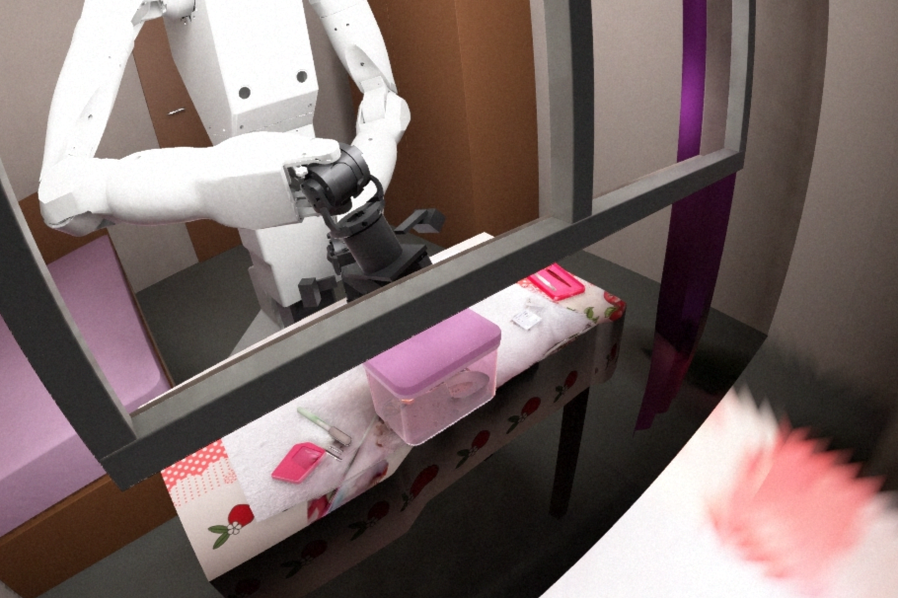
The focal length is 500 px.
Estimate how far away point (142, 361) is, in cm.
138.9
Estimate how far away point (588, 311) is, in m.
0.87
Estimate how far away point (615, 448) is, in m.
1.50
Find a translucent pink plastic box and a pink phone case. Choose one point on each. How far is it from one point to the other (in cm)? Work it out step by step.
Translucent pink plastic box: pixel (478, 388), depth ≈ 68.8 cm
Pink phone case: pixel (562, 289), depth ≈ 93.1 cm
Gap in the image plane ≈ 27.1 cm
Depth gap = 93.1 - 68.8 = 24.3 cm
Total distance = sqrt(gap in the image plane^2 + depth gap^2) = sqrt(27.1^2 + 24.3^2) = 36.4 cm
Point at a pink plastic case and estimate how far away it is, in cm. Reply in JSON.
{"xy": [298, 459], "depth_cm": 67.9}
